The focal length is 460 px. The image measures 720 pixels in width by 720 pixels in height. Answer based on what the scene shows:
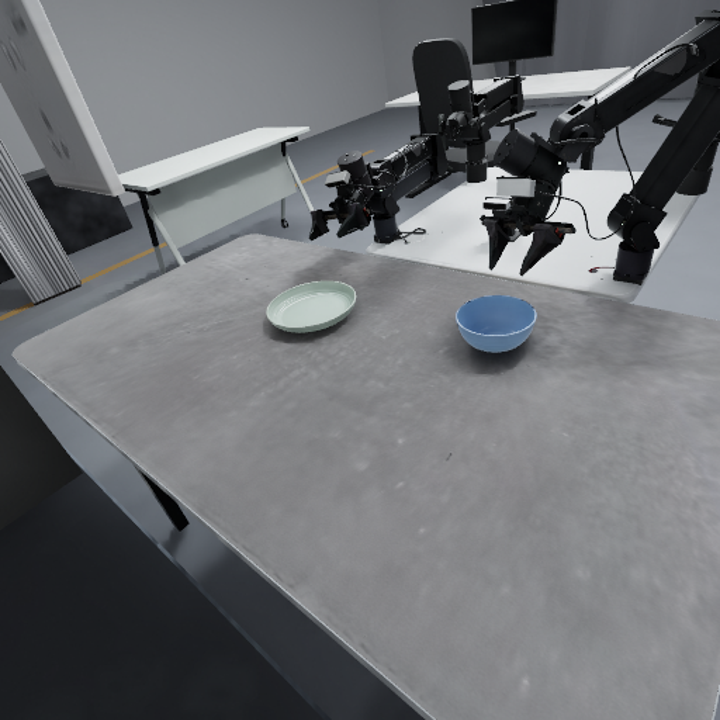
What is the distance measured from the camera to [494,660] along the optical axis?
0.436 metres

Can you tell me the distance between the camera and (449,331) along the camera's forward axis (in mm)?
888

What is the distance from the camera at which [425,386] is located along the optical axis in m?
0.770

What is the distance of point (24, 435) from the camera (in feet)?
5.379

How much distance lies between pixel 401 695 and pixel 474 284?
2.573 feet

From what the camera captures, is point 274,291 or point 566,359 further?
point 274,291

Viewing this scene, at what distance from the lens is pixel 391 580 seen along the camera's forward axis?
1.685 ft

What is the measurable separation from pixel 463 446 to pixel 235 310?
67.6 centimetres

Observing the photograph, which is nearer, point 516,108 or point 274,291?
point 274,291

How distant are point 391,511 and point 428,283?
608 millimetres

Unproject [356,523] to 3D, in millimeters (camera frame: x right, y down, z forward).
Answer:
(-4, 204, 579)

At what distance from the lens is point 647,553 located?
0.492 meters

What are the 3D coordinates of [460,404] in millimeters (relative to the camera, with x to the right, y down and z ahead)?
(156, 69, 721)

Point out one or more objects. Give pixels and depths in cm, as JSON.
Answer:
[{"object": "green plate", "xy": [311, 298], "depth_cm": 107.8}, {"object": "blue bowl", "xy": [516, 319], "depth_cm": 84.3}]

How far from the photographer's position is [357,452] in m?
0.675

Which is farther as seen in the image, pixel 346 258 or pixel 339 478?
pixel 346 258

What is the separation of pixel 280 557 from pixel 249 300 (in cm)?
71.5

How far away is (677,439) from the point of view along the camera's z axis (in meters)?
0.603
